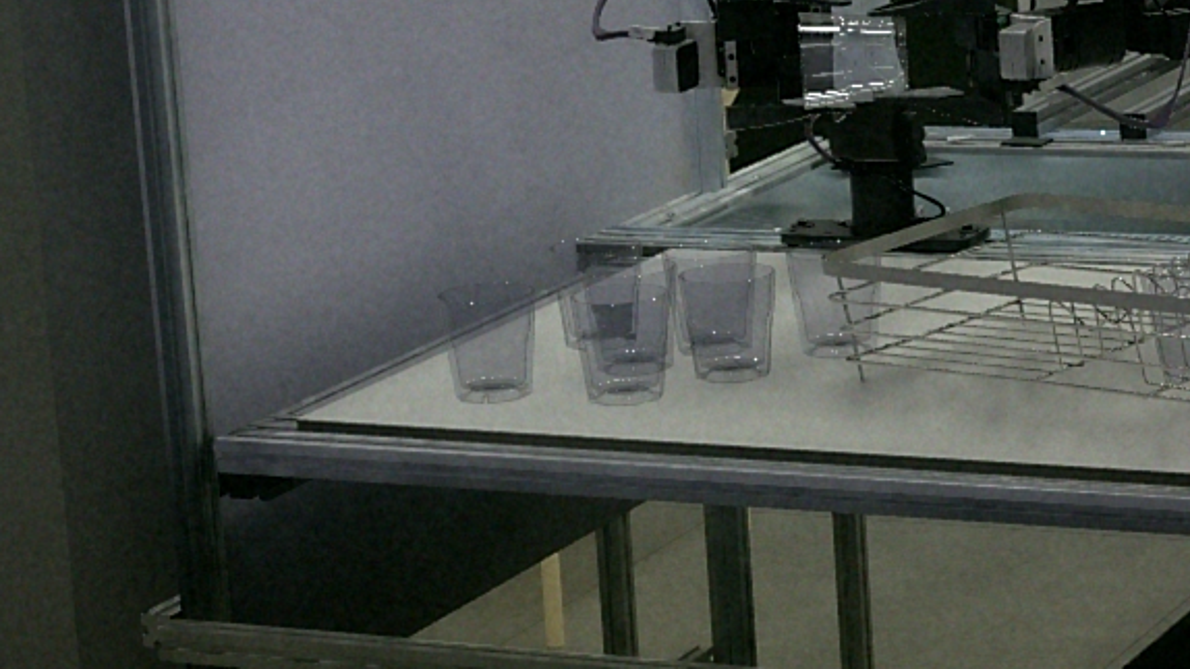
the clear cup near (x=861, y=71) observed depth (m):
3.6
the clear cup near (x=861, y=71) span across (m):
0.1
viewer distance to the wire dish rack near (x=1128, y=301) (m):
3.3
